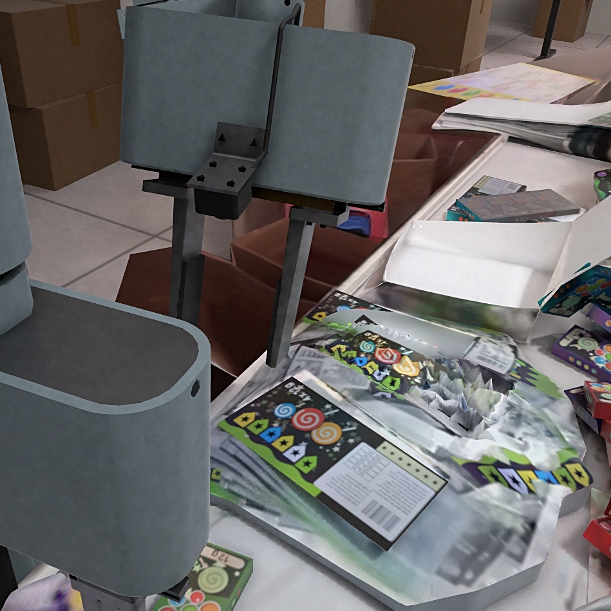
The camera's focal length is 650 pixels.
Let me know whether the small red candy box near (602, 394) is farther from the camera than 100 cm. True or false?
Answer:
False.
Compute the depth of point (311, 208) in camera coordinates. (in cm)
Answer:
~35.1 cm.
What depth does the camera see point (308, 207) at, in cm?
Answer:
~35.2 cm.
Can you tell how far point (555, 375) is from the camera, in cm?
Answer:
~72.4 cm.
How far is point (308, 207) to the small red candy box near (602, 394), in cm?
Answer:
~42.1 cm.
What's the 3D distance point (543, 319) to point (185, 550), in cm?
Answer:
~69.8 cm.
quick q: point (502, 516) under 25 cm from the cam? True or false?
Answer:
False.
